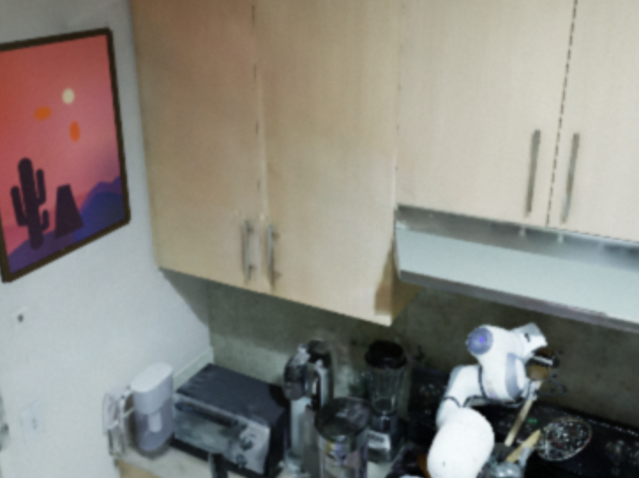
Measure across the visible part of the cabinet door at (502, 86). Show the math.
Actual size ~ 38.4 cm
Endpoints: (401, 74), (563, 94)
Size in pixels = sqrt((563 - 401)**2 + (94 - 74)**2) = 163 px
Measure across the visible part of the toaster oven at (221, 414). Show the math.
Actual size ~ 43.7 cm
Endpoints: (171, 393), (291, 443)
Size in pixels = sqrt((291 - 171)**2 + (443 - 393)**2) = 130 px
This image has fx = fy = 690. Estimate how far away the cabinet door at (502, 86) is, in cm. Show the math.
Distance = focal length * actual size / size in pixels = 690 * 38.4 / 163 = 162.6 cm
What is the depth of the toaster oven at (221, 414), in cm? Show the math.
Distance = focal length * actual size / size in pixels = 690 * 43.7 / 130 = 231.9 cm
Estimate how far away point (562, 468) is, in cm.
206.3
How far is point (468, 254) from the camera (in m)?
1.745
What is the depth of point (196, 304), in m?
2.713
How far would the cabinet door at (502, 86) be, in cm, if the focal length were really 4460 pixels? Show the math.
Distance = focal length * actual size / size in pixels = 4460 * 38.4 / 163 = 1050.7 cm
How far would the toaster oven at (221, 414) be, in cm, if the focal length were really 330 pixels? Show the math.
Distance = focal length * actual size / size in pixels = 330 * 43.7 / 130 = 110.9 cm
